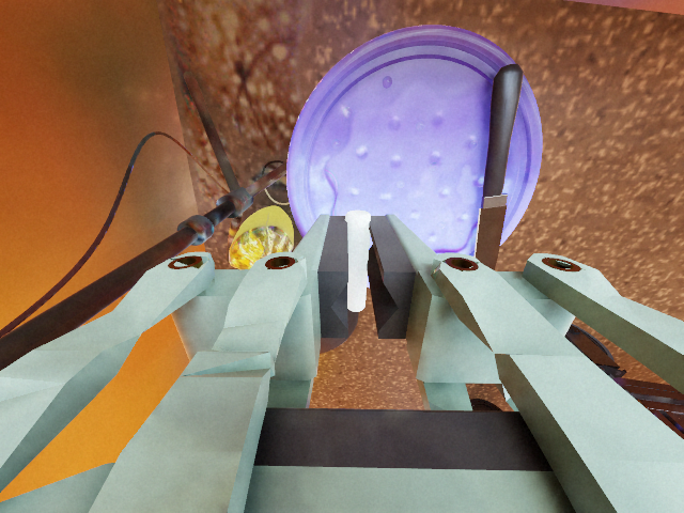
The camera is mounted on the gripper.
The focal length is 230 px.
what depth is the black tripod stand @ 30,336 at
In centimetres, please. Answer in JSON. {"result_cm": 11.5}
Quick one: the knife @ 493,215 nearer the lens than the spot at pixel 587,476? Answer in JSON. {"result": false}
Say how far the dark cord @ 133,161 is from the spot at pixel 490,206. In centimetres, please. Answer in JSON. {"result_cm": 34.5}
